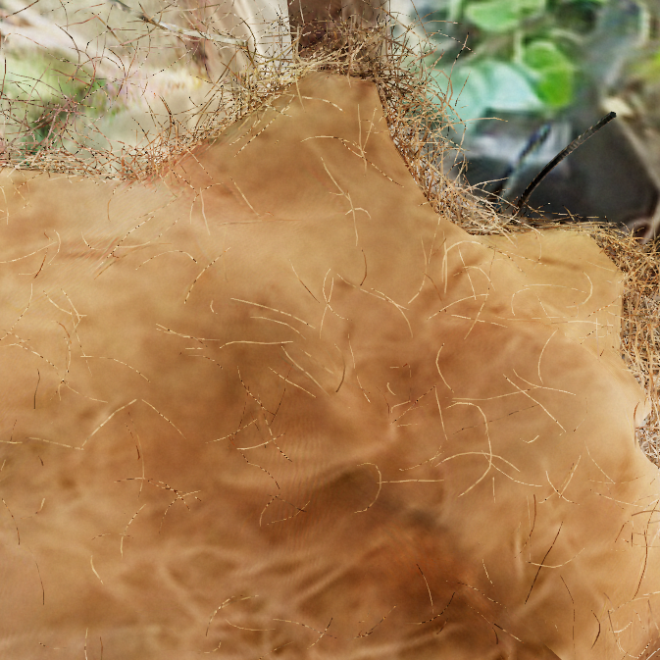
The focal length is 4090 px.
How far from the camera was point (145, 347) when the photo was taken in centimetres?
112.2

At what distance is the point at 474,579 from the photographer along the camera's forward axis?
1079 millimetres

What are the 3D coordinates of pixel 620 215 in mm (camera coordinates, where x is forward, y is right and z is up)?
(1288, 91, 36)

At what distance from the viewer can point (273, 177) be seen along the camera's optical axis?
1.160m

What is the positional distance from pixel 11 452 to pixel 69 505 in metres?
0.022

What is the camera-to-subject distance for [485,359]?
1.096 metres

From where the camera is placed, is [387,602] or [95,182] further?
[95,182]

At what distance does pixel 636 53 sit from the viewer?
128.3 cm

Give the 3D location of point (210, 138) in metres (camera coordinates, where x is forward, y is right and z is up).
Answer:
(1.178, -0.034, 0.055)

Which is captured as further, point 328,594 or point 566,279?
point 566,279

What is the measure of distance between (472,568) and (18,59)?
15.66 inches

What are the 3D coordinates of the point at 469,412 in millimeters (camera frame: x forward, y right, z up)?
(1080, 37, -22)

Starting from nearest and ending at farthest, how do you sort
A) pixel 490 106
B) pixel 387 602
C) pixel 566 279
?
pixel 387 602 < pixel 566 279 < pixel 490 106

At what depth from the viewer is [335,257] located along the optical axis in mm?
1121

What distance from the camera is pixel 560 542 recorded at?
109.1 cm

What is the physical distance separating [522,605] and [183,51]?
329 millimetres

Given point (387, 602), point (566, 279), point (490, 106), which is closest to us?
point (387, 602)

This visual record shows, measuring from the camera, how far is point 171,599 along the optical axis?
1.098 metres

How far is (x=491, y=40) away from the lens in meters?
1.284

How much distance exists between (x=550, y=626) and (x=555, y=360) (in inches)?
2.82

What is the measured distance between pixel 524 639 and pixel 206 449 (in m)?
0.103

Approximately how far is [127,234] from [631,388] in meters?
0.148

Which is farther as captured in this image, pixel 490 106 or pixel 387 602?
pixel 490 106
